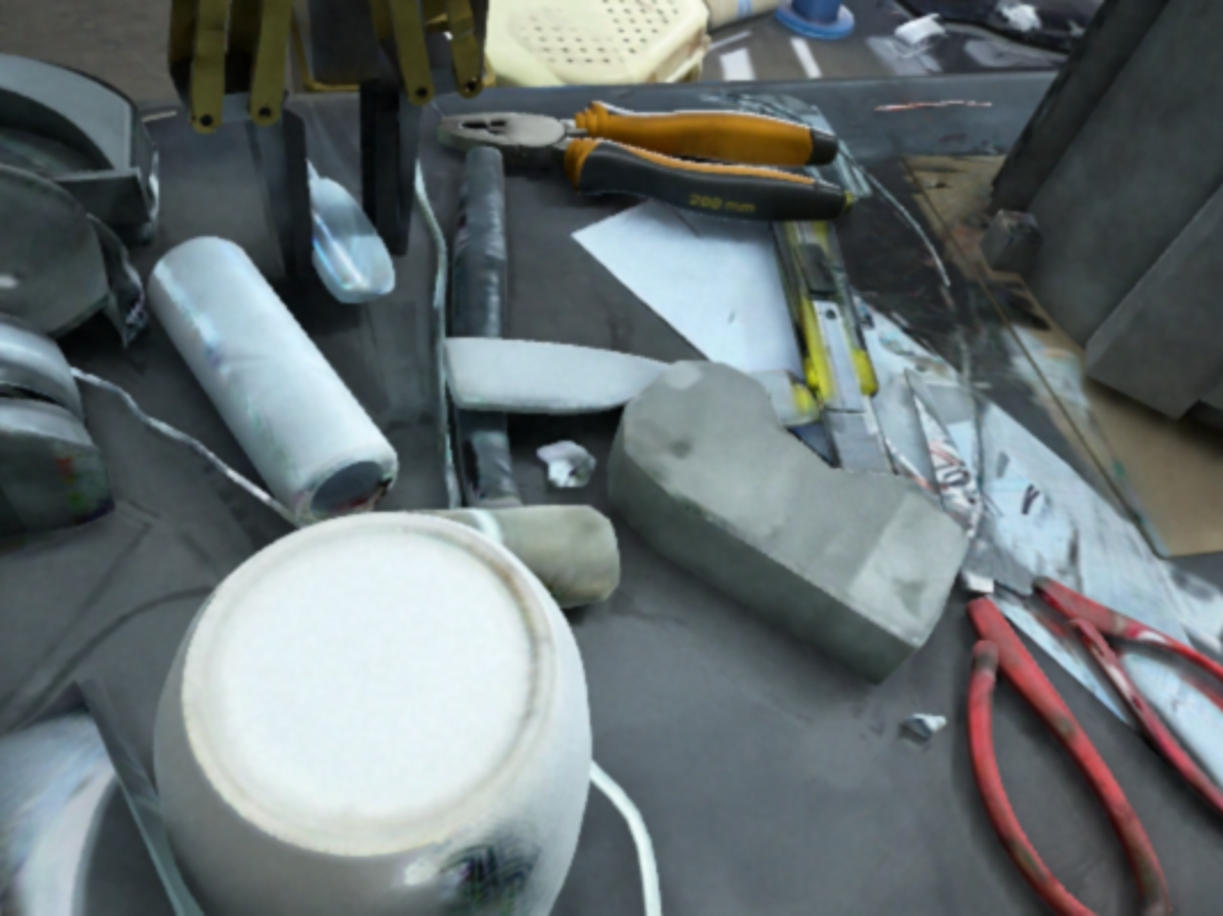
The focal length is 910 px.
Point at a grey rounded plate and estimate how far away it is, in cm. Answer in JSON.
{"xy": [14, 233], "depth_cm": 30.9}
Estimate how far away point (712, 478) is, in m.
0.301
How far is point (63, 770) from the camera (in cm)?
18.7
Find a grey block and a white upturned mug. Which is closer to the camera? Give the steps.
Grey block: pixel (882, 565), depth ≈ 29.0 cm
White upturned mug: pixel (345, 682), depth ≈ 16.3 cm
Comparison: 16.3 < 29.0
Answer: white upturned mug
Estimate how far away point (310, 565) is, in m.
0.176
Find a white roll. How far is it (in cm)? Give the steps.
Pixel: (242, 359)
Opposite edges: (222, 416), (314, 346)
Size in the image = √((314 − 222)² + (416 − 346)²) = 116 px
Real size ≈ 3.8 cm
Depth = focal length × real size ÷ size in the image = 910 × 3.8 ÷ 116 = 29.8 cm
